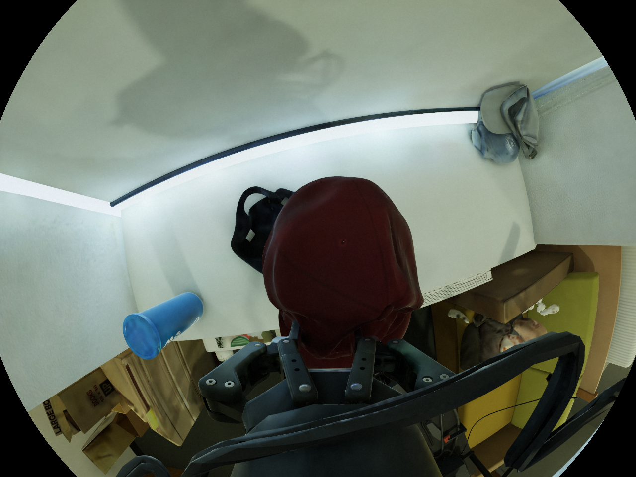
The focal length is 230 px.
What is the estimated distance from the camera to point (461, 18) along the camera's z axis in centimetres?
15.7

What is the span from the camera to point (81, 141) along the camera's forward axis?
192mm

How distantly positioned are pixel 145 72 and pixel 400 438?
0.336 metres

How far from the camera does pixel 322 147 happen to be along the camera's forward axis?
0.508 metres

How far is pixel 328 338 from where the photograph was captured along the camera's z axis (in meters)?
0.160

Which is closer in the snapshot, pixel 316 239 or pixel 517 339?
pixel 316 239

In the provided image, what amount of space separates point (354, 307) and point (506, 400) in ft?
5.886

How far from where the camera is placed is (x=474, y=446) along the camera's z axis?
36.22 inches

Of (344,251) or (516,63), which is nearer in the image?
(344,251)

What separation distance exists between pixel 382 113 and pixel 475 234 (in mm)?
395

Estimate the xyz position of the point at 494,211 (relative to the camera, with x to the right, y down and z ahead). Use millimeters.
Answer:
(508, -78, 537)

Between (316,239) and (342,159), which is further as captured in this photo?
(342,159)

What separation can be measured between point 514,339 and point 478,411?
657 mm

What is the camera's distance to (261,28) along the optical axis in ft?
0.536

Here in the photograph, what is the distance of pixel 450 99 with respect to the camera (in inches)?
16.89

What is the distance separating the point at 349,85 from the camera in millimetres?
325

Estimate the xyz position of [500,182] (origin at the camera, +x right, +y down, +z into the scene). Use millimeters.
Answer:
(548, -168, 540)
